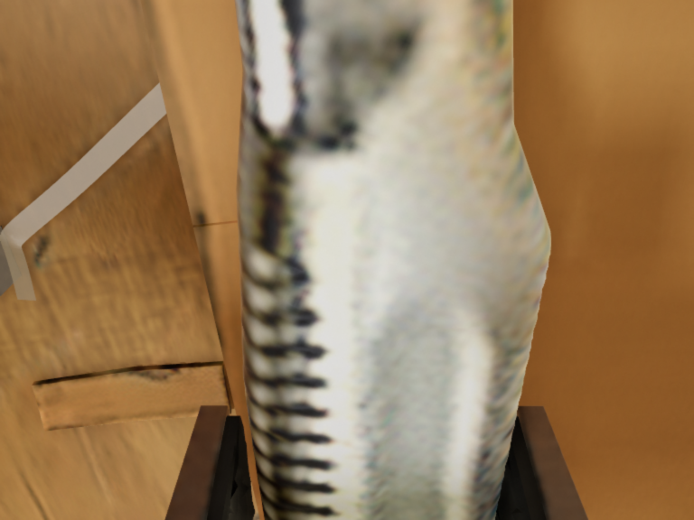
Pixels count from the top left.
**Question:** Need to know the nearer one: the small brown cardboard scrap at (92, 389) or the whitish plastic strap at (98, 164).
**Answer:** The whitish plastic strap

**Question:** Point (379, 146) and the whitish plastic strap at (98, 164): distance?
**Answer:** Approximately 0.177m

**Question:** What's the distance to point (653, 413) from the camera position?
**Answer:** Approximately 0.162m

